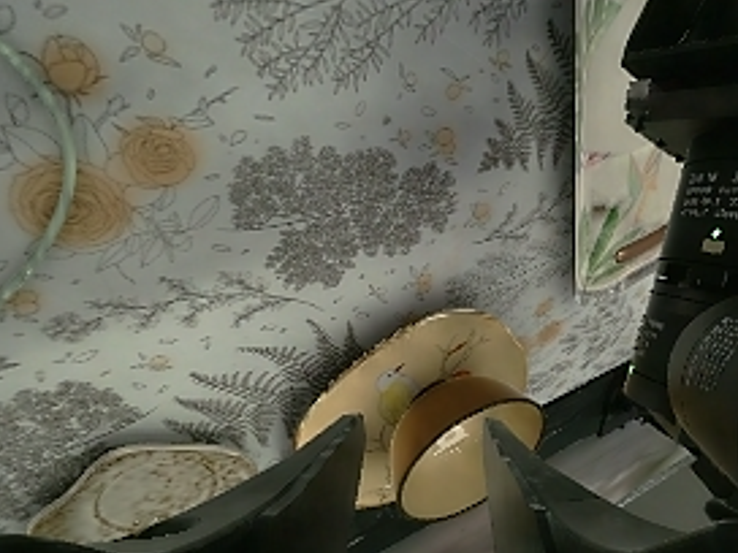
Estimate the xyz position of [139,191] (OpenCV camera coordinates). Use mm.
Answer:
(-95, -34, 245)

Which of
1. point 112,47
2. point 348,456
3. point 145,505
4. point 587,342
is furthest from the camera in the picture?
point 587,342

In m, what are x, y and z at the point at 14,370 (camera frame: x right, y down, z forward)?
(-0.162, 0.049, 0.268)

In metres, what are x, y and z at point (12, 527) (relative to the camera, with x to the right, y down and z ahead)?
(-0.200, 0.151, 0.316)

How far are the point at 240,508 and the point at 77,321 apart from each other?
0.219 metres

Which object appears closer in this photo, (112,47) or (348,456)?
(348,456)

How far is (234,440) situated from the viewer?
1.130 ft

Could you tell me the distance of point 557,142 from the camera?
12.24 inches

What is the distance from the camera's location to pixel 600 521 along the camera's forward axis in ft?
0.209

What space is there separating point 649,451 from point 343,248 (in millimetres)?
764

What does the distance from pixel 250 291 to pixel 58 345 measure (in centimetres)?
9.0

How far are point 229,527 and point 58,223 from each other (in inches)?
8.07

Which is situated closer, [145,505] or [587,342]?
[145,505]

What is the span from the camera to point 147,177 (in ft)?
0.797

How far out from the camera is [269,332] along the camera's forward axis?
0.308 m

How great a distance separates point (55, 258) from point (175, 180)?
61mm

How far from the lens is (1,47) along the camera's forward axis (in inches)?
8.02

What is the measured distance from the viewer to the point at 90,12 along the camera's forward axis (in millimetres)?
210

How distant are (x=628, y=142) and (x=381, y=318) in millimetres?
218

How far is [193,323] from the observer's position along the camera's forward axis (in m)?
0.288

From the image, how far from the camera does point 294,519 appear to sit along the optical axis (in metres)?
0.085

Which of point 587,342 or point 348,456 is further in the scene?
point 587,342

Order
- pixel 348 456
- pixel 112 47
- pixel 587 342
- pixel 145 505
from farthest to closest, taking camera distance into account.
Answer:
1. pixel 587 342
2. pixel 145 505
3. pixel 112 47
4. pixel 348 456
